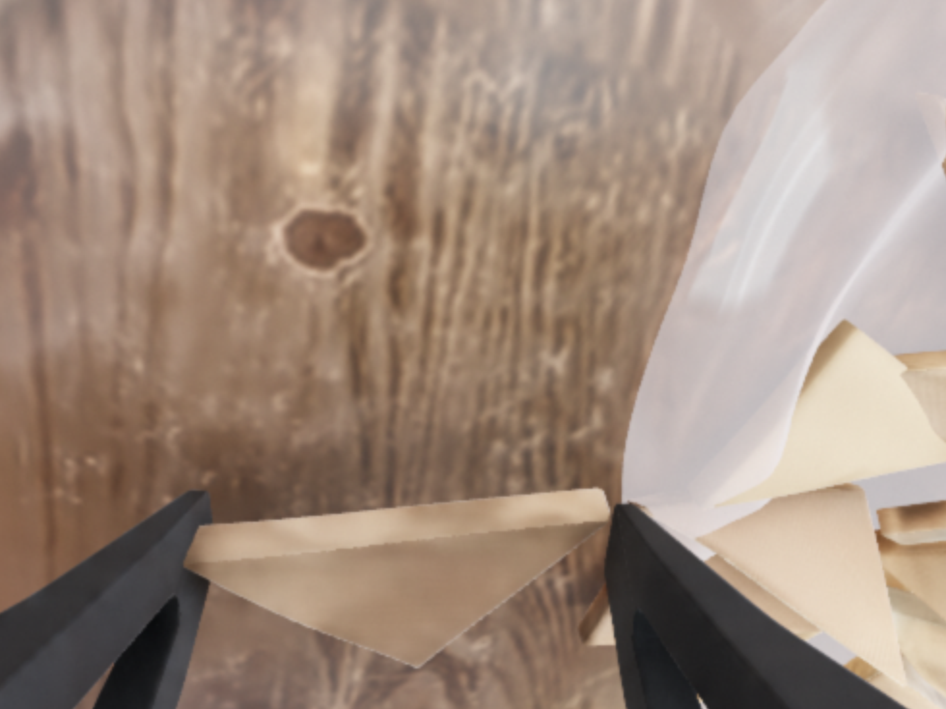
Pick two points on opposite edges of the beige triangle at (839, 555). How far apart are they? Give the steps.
True size ~ 2.6 cm
Edges: (799, 613), (870, 513)
Apparent size = sqrt((870 - 799)**2 + (613 - 513)**2) = 123 px
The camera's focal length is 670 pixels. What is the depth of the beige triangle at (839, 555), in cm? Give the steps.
Depth = focal length * true size / apparent size = 670 * 2.6 / 123 = 14.2 cm
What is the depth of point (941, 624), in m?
0.14
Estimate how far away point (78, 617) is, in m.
0.07
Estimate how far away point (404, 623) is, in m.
0.11
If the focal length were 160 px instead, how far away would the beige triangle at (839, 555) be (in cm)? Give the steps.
Depth = focal length * true size / apparent size = 160 * 2.6 / 123 = 3.4 cm
